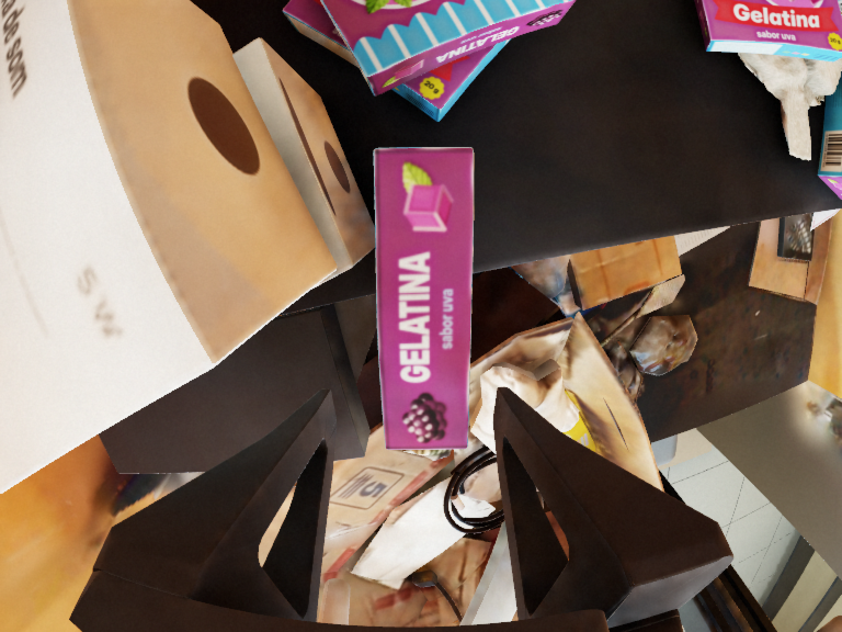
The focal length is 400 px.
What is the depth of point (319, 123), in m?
0.144
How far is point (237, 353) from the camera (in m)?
0.208
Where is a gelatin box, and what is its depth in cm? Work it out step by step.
Position in the image: (422, 381)
Endpoints: (376, 298), (471, 298)
Apparent span = 471 - 376 = 95 px
Physical span: about 2.6 cm
Distance = focal length * physical span / apparent span = 400 * 2.6 / 95 = 10.9 cm
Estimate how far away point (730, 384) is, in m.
0.628
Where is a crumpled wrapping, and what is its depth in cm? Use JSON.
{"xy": [660, 348], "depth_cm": 55.4}
